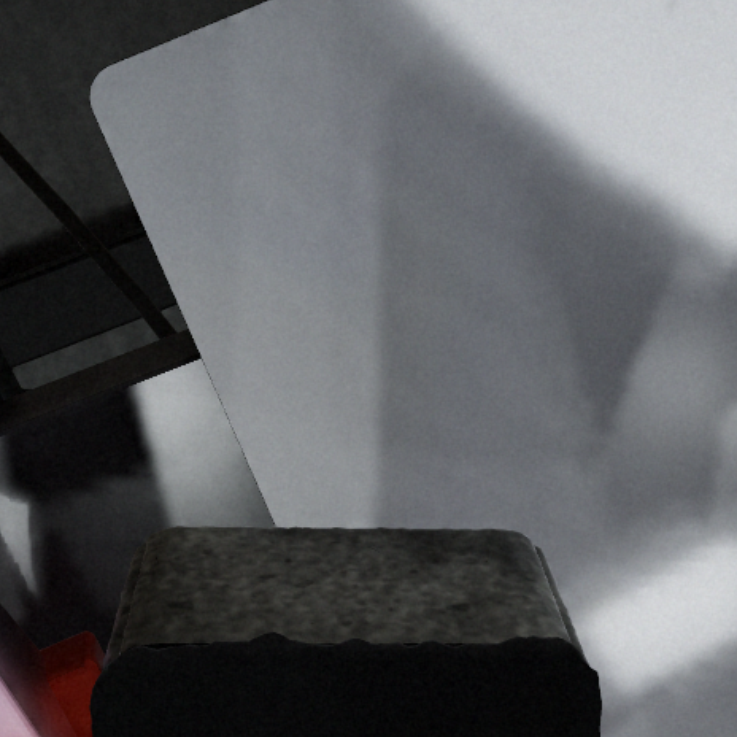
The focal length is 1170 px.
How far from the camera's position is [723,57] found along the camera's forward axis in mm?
198

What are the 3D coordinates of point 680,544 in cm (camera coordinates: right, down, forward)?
(6.0, 3.4, 22.8)

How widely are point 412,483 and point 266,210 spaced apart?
2.34 inches

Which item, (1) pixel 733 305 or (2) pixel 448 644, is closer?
(2) pixel 448 644

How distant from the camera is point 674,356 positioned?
8.48 inches

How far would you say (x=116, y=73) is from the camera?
0.198 metres

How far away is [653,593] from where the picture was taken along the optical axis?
9.12 inches

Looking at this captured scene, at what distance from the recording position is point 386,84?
199 mm

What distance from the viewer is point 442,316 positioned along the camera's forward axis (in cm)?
21.3

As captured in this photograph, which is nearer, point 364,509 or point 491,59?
point 491,59

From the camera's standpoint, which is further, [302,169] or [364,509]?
[364,509]

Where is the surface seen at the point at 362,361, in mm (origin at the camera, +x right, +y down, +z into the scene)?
(-1, -1, 216)

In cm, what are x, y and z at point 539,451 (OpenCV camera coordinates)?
(3.2, 1.6, 22.2)

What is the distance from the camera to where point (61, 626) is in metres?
0.229

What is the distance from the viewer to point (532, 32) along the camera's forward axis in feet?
0.644

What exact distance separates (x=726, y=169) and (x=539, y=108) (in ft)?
0.112

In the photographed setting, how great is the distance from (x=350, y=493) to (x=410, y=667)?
0.364 ft

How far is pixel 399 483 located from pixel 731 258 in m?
0.073

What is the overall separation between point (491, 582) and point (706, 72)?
4.35 inches

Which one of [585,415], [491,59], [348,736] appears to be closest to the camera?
[348,736]

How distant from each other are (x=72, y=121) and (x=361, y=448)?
2.900 feet

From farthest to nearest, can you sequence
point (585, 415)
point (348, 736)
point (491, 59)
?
point (585, 415) > point (491, 59) > point (348, 736)

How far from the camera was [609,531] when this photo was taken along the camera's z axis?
0.745 ft
